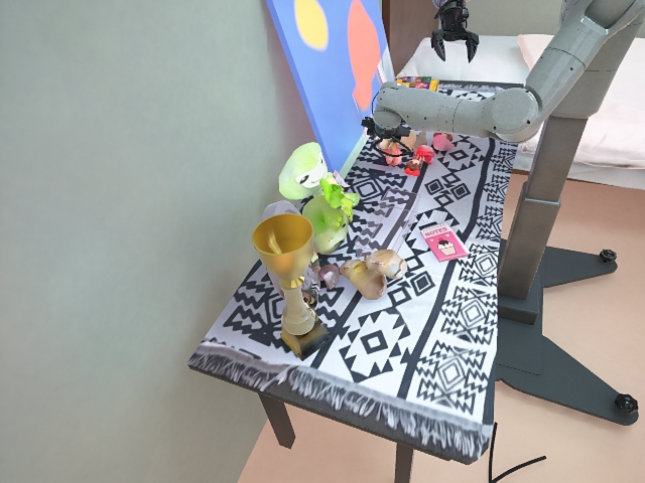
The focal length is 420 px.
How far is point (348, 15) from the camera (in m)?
1.389
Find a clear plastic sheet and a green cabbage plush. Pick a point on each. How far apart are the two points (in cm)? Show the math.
Clear plastic sheet: pixel (386, 220), depth ≈ 119.8 cm
Green cabbage plush: pixel (325, 212), depth ≈ 105.7 cm
Offset across the image ≈ 17.8 cm
Depth offset = 119.8 - 105.7 = 14.1 cm
Total distance = √(offset across the image² + depth offset²) = √(17.8² + 14.1²) = 22.7 cm
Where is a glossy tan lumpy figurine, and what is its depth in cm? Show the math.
Pixel: (371, 284)
Edge pixels: (355, 287), (392, 250)
Apparent size = √((392 - 355)² + (287 - 250)²) = 52 px
Real size ≈ 12.3 cm
Distance from the camera = focal length · real size / apparent size = 420 · 12.3 / 52 = 99.3 cm
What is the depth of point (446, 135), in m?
1.471
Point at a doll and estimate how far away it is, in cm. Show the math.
Pixel: (412, 170)
Edge pixels: (410, 174), (431, 147)
Apparent size = √((431 - 410)² + (174 - 147)²) = 34 px
Real size ≈ 11.5 cm
Distance from the camera = focal length · real size / apparent size = 420 · 11.5 / 34 = 142.1 cm
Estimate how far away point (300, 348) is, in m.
0.871
